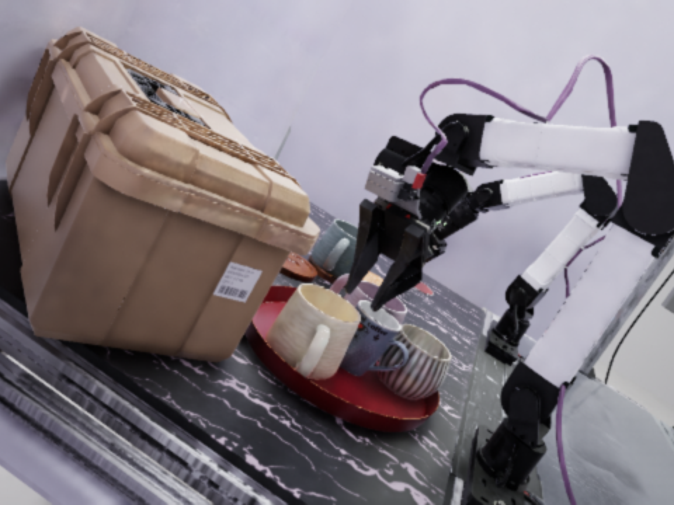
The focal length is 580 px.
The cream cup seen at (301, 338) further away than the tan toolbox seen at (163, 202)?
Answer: Yes
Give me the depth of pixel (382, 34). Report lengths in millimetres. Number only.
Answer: 1566
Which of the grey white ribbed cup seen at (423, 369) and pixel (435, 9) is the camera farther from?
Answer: pixel (435, 9)
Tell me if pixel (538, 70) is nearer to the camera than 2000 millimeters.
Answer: Yes
